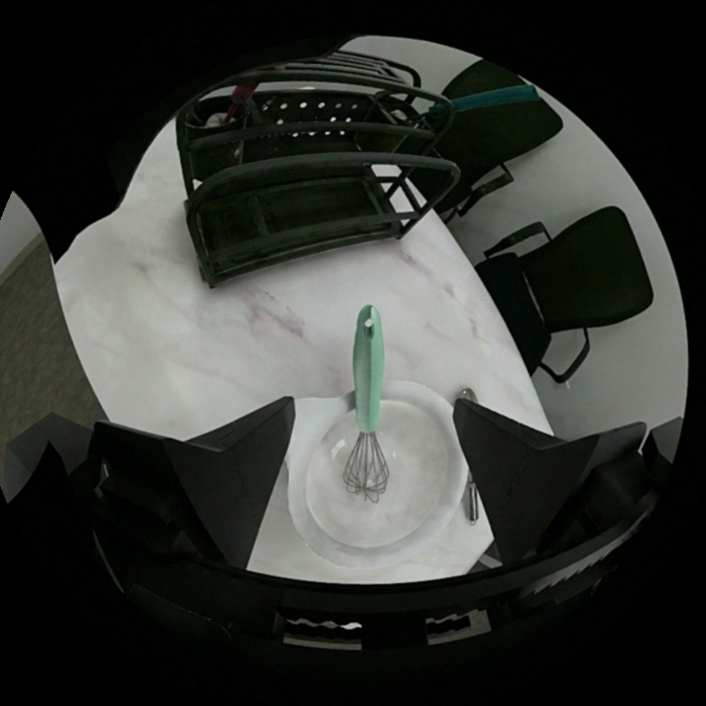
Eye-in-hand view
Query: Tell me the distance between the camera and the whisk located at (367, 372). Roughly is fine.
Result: 20 cm
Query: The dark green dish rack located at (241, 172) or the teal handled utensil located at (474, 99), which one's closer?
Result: The dark green dish rack
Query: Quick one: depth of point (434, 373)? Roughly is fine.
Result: 44 cm
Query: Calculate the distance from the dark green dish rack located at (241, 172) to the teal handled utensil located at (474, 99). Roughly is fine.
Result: 31 cm
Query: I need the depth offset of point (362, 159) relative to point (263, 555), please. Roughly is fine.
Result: -10 cm
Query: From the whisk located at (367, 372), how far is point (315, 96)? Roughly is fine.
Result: 35 cm
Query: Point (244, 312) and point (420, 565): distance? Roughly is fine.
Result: 55 cm
